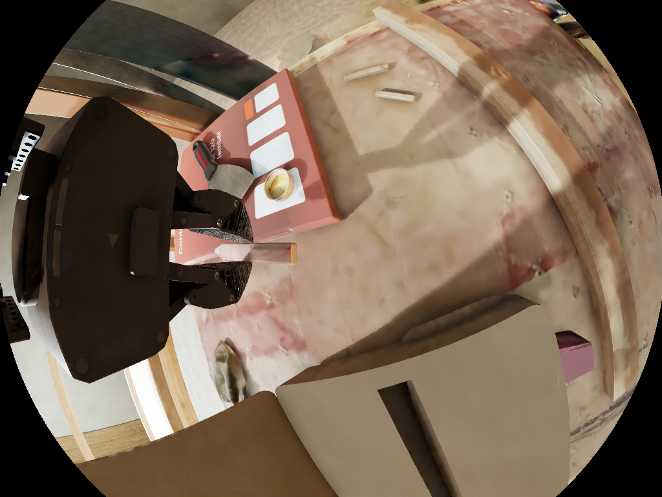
Relative to the camera, is the long brown wooden plank at (575, 181) farther off than the grey metal scraper at (217, 178)? No.
Relative to the camera, is the round cap at (277, 181) farther off than the spot at pixel (234, 126)? No.
Relative to the camera, is the spot at pixel (454, 358) farther off than the spot at pixel (368, 88)? No.
Relative to the camera, is the spot at pixel (204, 471) farther off than the spot at pixel (289, 103)? No.
Range to the spot at pixel (432, 442)? In cm, please. 15.7 centimetres.
Report the depth value at the spot at pixel (470, 164). In cm, please. 18.3 centimetres.
In three-dimensional space, how far apart are the long brown wooden plank at (575, 181) and the spot at pixel (432, 442)? In cm, please. 27.7 centimetres.
Could you work out the distance between the round cap at (277, 181) and the spot at pixel (234, 126)? In cm, please. 16.2 centimetres.
